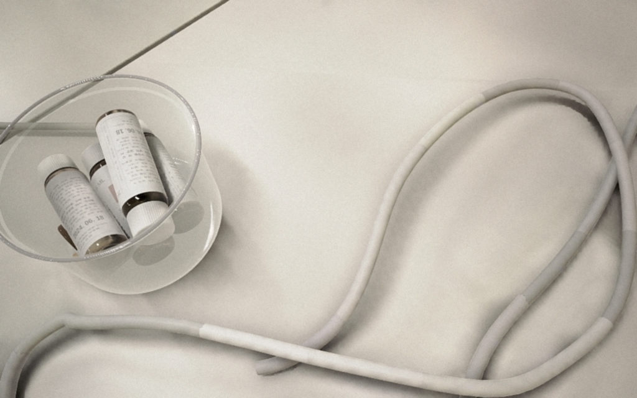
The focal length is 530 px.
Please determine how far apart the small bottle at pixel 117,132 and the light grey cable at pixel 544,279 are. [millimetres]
About 242 millimetres, straight-line.
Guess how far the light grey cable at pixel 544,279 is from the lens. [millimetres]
It's 284 millimetres away.
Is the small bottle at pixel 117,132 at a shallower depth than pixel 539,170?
Yes
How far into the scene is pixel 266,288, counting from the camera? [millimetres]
Its depth is about 310 millimetres.
